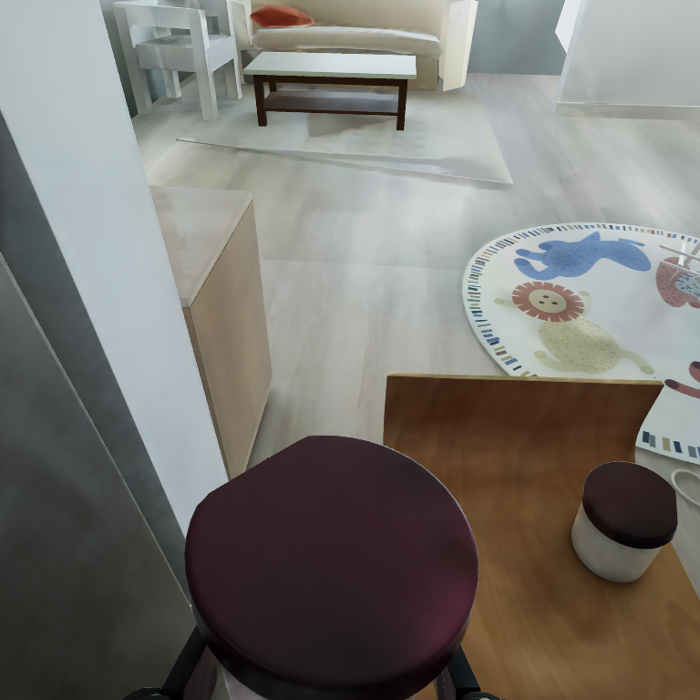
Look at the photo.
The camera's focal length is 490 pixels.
Kindly provide the distance between the spot at (164, 356) and the spot at (278, 571). Measure in m.
Answer:
0.557 meters.
Compare the depth of the spot at (215, 310) and the spot at (402, 449). Which is farther?
Answer:
The spot at (215, 310).
What's the range from the camera to the spot at (134, 644) (m)?
Answer:
0.561 meters.
The spot at (96, 633) is how far from the spot at (215, 310) (m)?
Answer:
0.627 meters.
Pick the nearer of the spot at (33, 258) and the spot at (164, 356).
Answer:
The spot at (33, 258).
How much deeper does the spot at (96, 633) sit in the image than the spot at (278, 571) (m)?
Answer:
0.322 meters.
